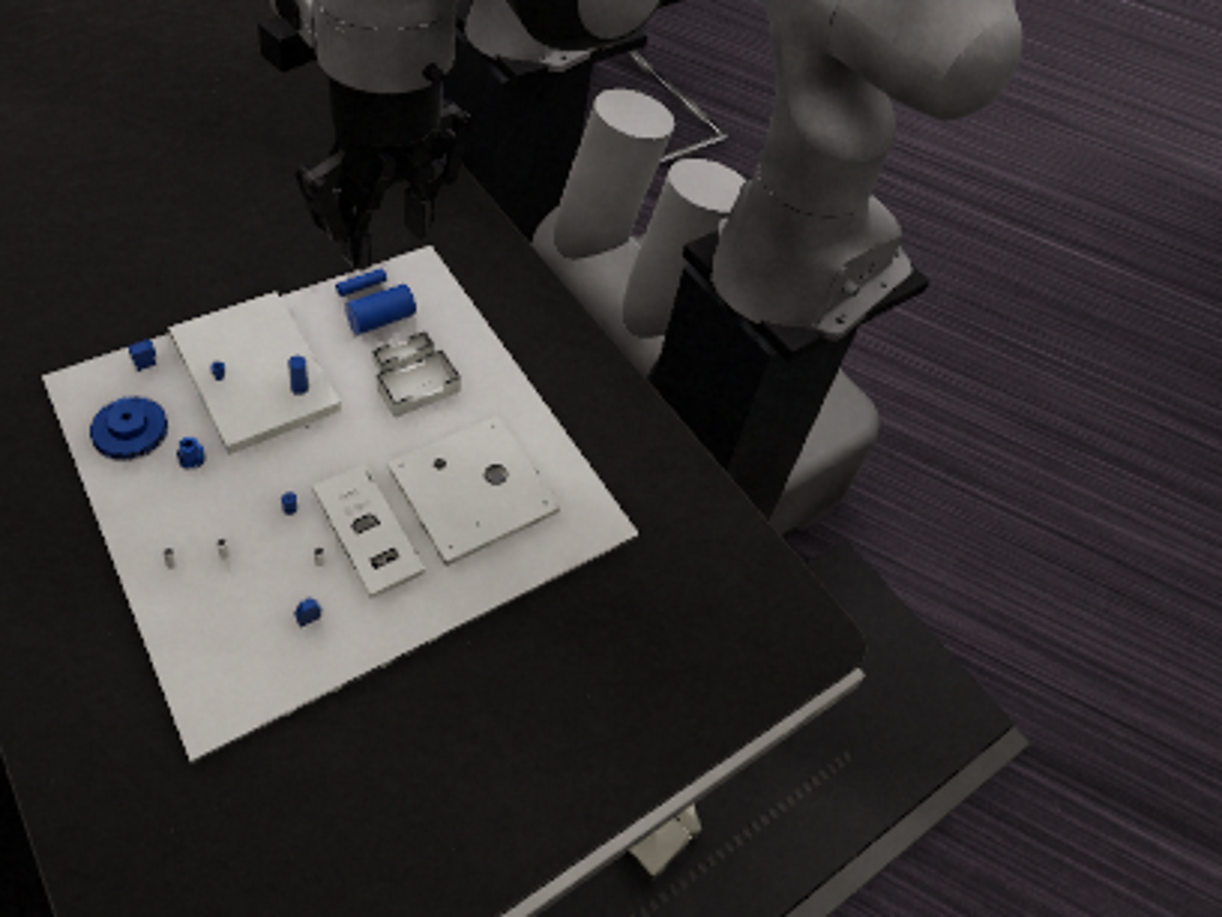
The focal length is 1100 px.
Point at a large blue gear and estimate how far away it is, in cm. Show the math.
Position in the image: (112, 433)
Edges: (89, 428), (166, 428)
Span in the image = 166 - 89 = 77 px
Real span ≈ 6.3 cm
Depth = focal length * real span / span in the image = 1100 * 6.3 / 77 = 90.0 cm
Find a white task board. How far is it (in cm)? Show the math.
Position in the image: (432, 549)
Edges: (117, 569), (544, 403)
Span in the image = sqrt((544 - 117)^2 + (569 - 403)^2) = 458 px
Real span ≈ 38.2 cm
Depth = focal length * real span / span in the image = 1100 * 38.2 / 458 = 91.7 cm
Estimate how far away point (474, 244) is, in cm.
115.9
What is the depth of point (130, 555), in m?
0.871
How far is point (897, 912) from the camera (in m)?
1.456
